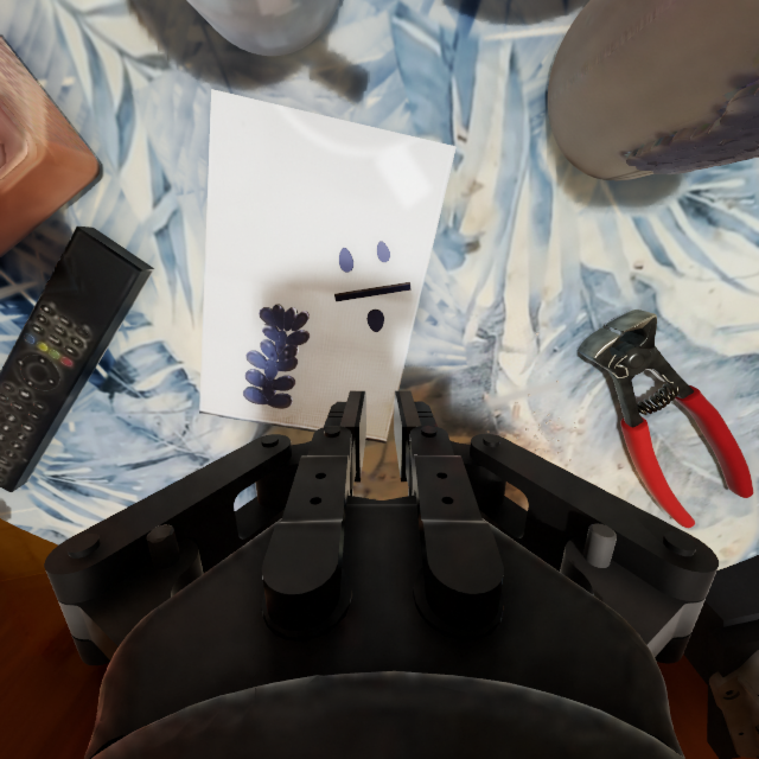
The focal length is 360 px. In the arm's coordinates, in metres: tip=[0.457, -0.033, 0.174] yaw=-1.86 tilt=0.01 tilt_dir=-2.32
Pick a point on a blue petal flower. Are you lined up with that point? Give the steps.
Blue petal flower: pixel (256, 377)
Spot straight below the gripper: (377, 348)
Offset right in the image ~ -0.088 m
Offset up in the image ~ -0.020 m
Image right, in the arm's axes = (cos(yaw), sin(yaw)) = (cos(-1.86), sin(-1.86)) = (-0.285, -0.958)
Image up, in the arm's axes = (-sin(yaw), cos(yaw)) = (0.958, -0.285)
Move = offset right * image right + offset up * image up = -0.088 * (-0.285, -0.958) + (-0.020) * (0.958, -0.285) = (0.006, 0.090) m
New position = tip + move = (0.457, -0.033) + (0.006, 0.090) = (0.463, 0.057) m
Distance to move = sqrt(0.006**2 + 0.090**2) = 0.090 m
Lined up (within 0.02 m)? 0.090 >= 0.02, so no
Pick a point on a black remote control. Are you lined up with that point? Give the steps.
Black remote control: pixel (80, 275)
Spot straight below the gripper: (377, 348)
Offset right in the image ~ -0.189 m
Offset up in the image ~ 0.052 m
Image right, in the arm's axes = (cos(yaw), sin(yaw)) = (cos(-1.86), sin(-1.86)) = (-0.285, -0.958)
Image up, in the arm's axes = (-sin(yaw), cos(yaw)) = (0.958, -0.285)
Move = offset right * image right + offset up * image up = -0.189 * (-0.285, -0.958) + 0.052 * (0.958, -0.285) = (0.104, 0.166) m
New position = tip + move = (0.457, -0.033) + (0.104, 0.166) = (0.561, 0.133) m
Distance to move = sqrt(0.104**2 + 0.166**2) = 0.196 m
Lined up (within 0.02 m)? 0.196 >= 0.02, so no
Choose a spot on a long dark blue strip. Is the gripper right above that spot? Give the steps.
Long dark blue strip: pixel (386, 291)
Spot straight below the gripper: (377, 348)
Offset right in the image ~ 0.007 m
Offset up in the image ~ 0.041 m
Image right, in the arm's axes = (cos(yaw), sin(yaw)) = (cos(-1.86), sin(-1.86)) = (-0.285, -0.958)
Image up, in the arm's axes = (-sin(yaw), cos(yaw)) = (0.958, -0.285)
Move = offset right * image right + offset up * image up = 0.007 * (-0.285, -0.958) + 0.041 * (0.958, -0.285) = (0.037, -0.018) m
New position = tip + move = (0.457, -0.033) + (0.037, -0.018) = (0.494, -0.051) m
Distance to move = sqrt(0.037**2 + (-0.018)**2) = 0.041 m
Lined up (within 0.02 m)? 0.041 >= 0.02, so no
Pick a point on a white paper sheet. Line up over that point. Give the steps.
White paper sheet: pixel (304, 178)
Spot straight below the gripper: (377, 348)
Offset right in the image ~ -0.044 m
Offset up in the image ~ 0.109 m
Image right, in the arm's axes = (cos(yaw), sin(yaw)) = (cos(-1.86), sin(-1.86)) = (-0.285, -0.958)
Image up, in the arm's axes = (-sin(yaw), cos(yaw)) = (0.958, -0.285)
Move = offset right * image right + offset up * image up = -0.044 * (-0.285, -0.958) + 0.109 * (0.958, -0.285) = (0.117, 0.011) m
New position = tip + move = (0.457, -0.033) + (0.117, 0.011) = (0.574, -0.022) m
Distance to move = sqrt(0.117**2 + 0.011**2) = 0.118 m
Lined up to begin with (within 0.02 m)? 0.118 >= 0.02, so no
